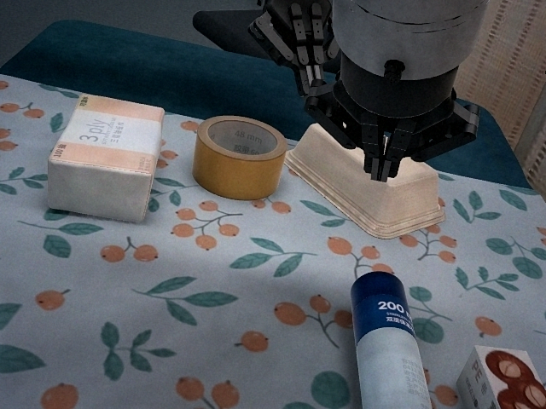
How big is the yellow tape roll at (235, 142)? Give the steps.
Actual size ≈ 9.5 cm
Edge pixels: (194, 151), (283, 164)
Size in the image = √((283 − 194)² + (164 − 151)²) = 90 px
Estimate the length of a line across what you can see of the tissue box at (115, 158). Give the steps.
Actual size ≈ 9.3 cm
Edge pixels: (53, 148), (155, 165)
Size in the image = √((155 − 53)² + (165 − 148)²) = 103 px
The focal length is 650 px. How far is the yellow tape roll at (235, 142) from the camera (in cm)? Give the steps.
Depth = focal length × actual size / size in the image = 650 × 9.5 / 90 = 68.6 cm
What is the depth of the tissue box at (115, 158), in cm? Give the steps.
Depth = focal length × actual size / size in the image = 650 × 9.3 / 103 = 58.7 cm
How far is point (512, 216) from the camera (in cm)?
77.5
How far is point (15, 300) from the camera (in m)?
0.509
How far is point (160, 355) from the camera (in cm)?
49.1
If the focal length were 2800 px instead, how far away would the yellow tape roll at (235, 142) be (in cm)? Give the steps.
Depth = focal length × actual size / size in the image = 2800 × 9.5 / 90 = 295.6 cm
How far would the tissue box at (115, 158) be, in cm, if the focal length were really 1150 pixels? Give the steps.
Depth = focal length × actual size / size in the image = 1150 × 9.3 / 103 = 103.8 cm
